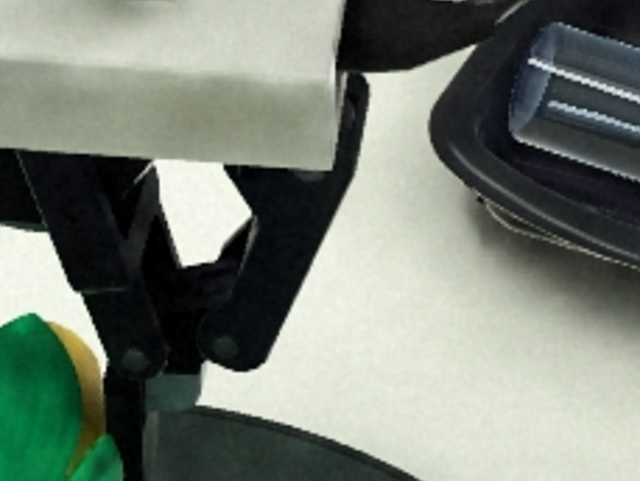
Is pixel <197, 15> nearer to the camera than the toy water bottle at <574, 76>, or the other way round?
Pixel <197, 15>, by the look of it.
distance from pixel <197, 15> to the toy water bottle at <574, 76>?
That's roughly 385 mm.
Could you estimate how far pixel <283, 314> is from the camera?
Pixel <283, 314> sits about 467 mm away.
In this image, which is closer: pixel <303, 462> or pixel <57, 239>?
Pixel <57, 239>, I think.
